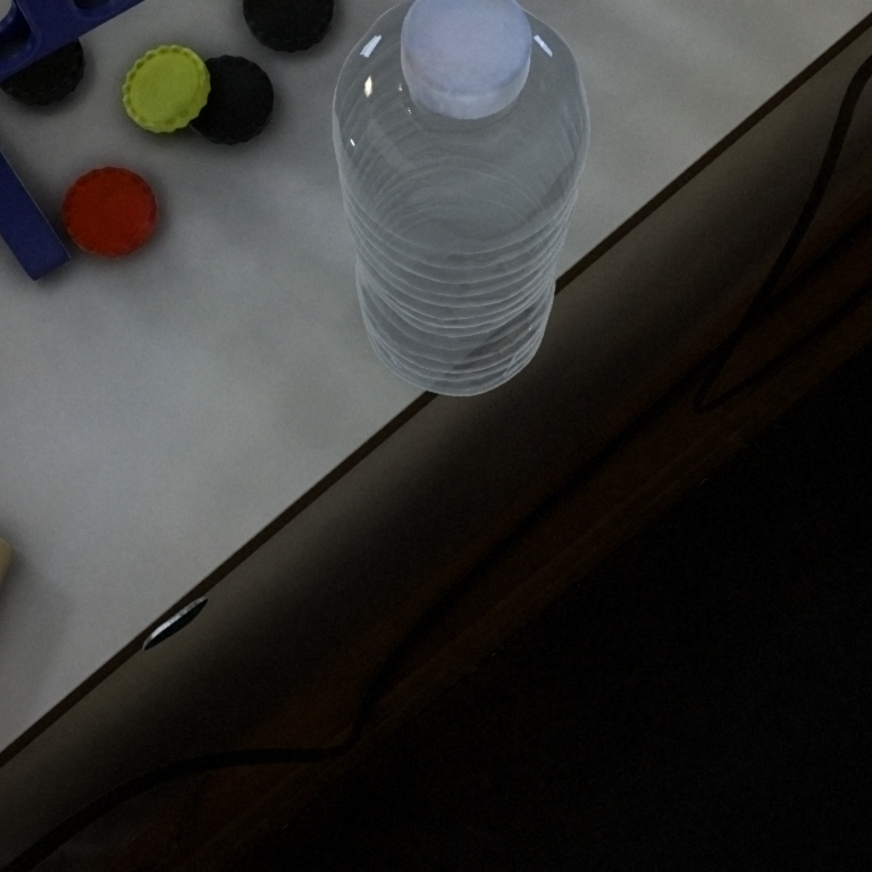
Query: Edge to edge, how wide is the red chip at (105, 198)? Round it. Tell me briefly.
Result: The true width of the red chip at (105, 198) is 0.03 metres.
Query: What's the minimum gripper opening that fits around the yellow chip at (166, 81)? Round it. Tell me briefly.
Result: The breadth of the yellow chip at (166, 81) is about 0.03 metres.
